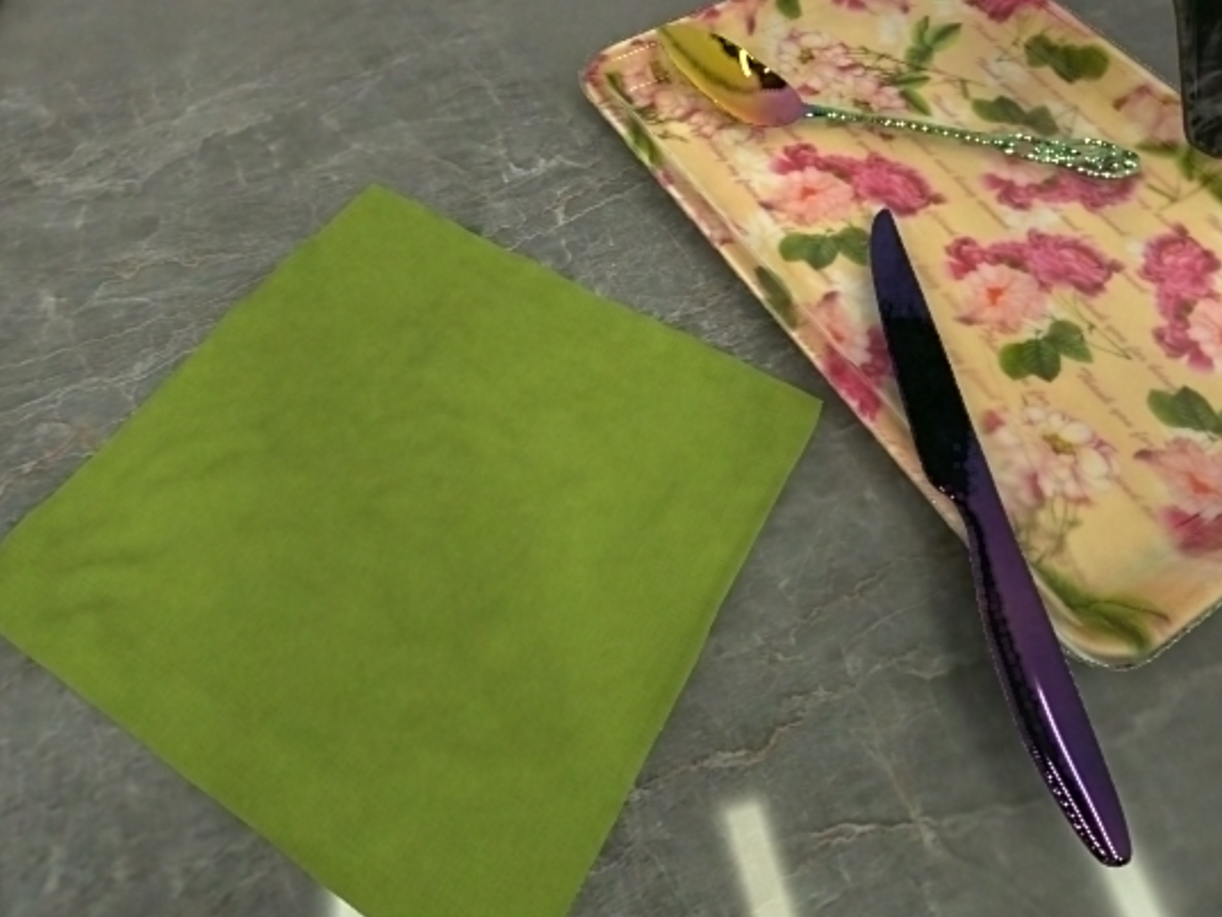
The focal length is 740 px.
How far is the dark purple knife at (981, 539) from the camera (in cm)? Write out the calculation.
Physical size ≈ 19.4 cm
Edge pixels: (869, 253), (1109, 866)
Size in pixels = √((1109 - 869)² + (866 - 253)²) = 658 px
Distance = focal length × physical size / size in pixels = 740 × 19.4 / 658 = 21.8 cm
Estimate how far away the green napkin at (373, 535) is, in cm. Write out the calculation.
Physical size ≈ 20.2 cm
Edge pixels: (233, 812), (516, 254)
Size in pixels = √((516 - 233)² + (812 - 254)²) = 626 px
Distance = focal length × physical size / size in pixels = 740 × 20.2 / 626 = 23.9 cm
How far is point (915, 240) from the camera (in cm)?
28.8
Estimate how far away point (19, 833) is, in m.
0.198
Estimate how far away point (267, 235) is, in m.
0.292
